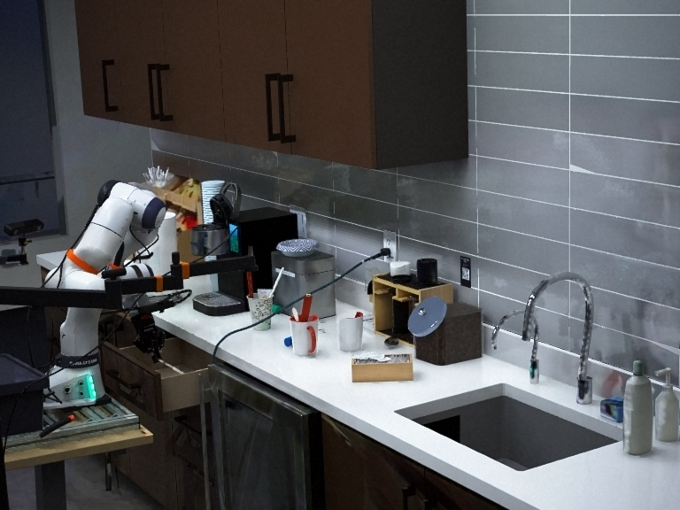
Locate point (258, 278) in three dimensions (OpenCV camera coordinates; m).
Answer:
(-0.289, 0.084, 4.352)

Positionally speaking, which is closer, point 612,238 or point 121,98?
point 612,238

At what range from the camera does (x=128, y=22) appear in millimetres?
4871

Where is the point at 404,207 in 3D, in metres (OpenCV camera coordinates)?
(0.212, -0.157, 4.035)

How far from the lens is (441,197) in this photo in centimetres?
385.1

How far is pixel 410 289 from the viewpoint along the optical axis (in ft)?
12.506

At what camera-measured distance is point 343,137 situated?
3627mm

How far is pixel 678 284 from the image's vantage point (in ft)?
10.018

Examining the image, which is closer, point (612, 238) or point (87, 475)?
point (612, 238)

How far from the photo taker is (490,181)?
3.631 metres

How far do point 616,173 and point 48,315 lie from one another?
121.84 inches

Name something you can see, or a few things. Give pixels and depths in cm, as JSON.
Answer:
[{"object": "black canister", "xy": [426, 265], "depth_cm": 381.0}, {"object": "mini fridge door", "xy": [258, 425], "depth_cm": 368.2}]

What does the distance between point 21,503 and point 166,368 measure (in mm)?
1087

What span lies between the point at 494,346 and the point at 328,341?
756 millimetres

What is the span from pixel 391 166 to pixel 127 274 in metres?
1.034

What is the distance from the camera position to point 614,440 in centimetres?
313.7

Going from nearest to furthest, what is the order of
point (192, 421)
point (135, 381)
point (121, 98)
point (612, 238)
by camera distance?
point (612, 238) → point (135, 381) → point (192, 421) → point (121, 98)

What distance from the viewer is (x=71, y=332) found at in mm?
3603
